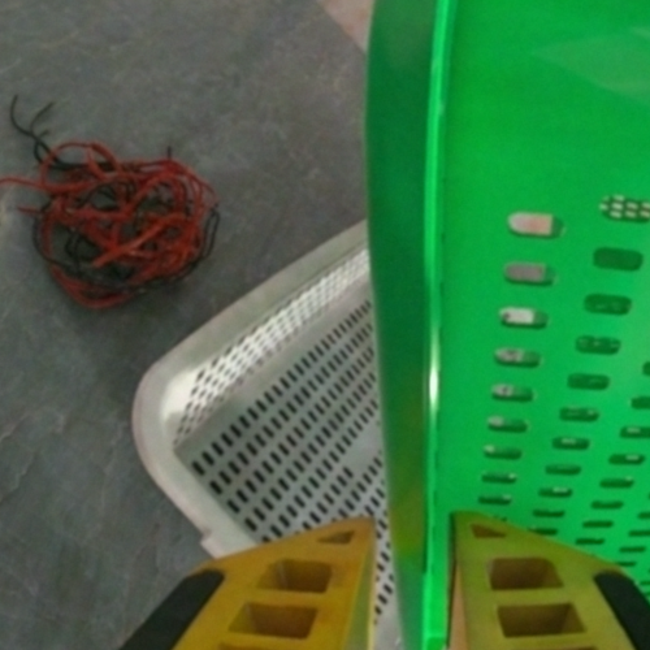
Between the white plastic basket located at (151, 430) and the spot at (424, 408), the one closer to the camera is the spot at (424, 408).
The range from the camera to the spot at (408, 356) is 5.8cm.
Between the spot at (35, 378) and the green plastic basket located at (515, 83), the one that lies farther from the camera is the spot at (35, 378).
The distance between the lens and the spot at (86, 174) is 28.5cm.
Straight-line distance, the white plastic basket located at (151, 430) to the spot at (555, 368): 15.3cm.
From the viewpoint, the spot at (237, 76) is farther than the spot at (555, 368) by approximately 41.9cm.
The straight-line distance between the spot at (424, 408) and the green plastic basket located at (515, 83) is 4.2cm.
